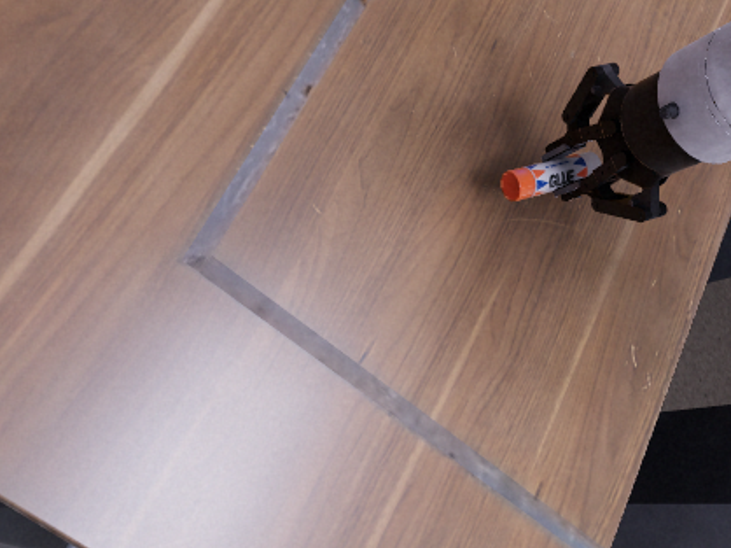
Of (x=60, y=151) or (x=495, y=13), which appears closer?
(x=60, y=151)

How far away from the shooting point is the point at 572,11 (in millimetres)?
984

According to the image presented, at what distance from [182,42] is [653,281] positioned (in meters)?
0.516

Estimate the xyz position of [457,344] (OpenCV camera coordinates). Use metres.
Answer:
(0.080, 0.061, 0.828)

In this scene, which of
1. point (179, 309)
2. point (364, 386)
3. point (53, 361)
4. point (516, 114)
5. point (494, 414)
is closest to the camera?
point (53, 361)

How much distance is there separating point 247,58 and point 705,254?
1.736 feet

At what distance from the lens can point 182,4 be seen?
76.6 centimetres

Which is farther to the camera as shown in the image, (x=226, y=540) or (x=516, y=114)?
(x=516, y=114)

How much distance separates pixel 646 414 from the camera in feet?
3.014

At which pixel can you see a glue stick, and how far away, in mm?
(529, 184), 815 mm

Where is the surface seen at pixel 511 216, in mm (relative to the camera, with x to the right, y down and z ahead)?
(136, -54, 888)

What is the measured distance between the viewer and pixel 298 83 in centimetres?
80.4

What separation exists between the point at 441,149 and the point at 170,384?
1.093 feet

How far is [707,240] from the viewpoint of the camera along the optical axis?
3.320 feet

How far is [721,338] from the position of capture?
226.2 centimetres

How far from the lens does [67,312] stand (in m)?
0.670

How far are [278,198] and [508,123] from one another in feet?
0.856

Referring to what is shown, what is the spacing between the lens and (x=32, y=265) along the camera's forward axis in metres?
0.665
